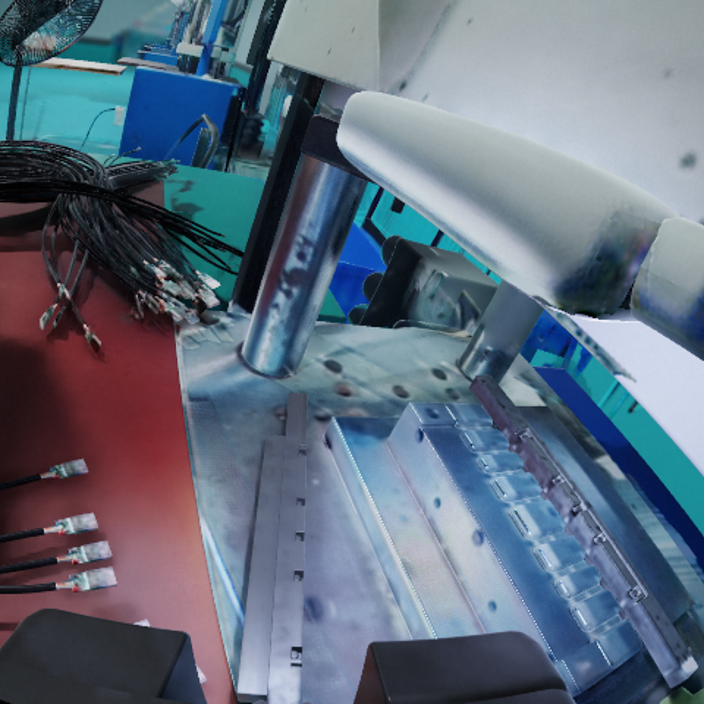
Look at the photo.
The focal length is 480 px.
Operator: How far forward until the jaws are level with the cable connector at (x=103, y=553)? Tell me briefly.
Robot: 2.1 inches more.
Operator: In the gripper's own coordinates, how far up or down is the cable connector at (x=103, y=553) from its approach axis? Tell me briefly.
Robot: Just 1.0 inches up.
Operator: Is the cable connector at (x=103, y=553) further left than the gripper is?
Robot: Yep.
